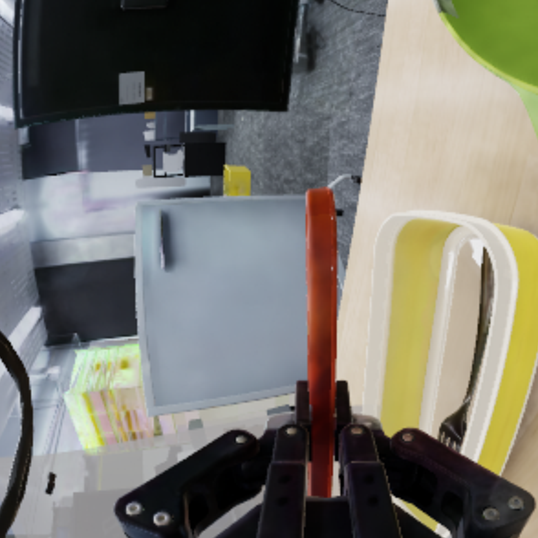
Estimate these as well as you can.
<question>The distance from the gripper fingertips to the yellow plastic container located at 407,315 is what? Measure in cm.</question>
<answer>roughly 12.9 cm</answer>
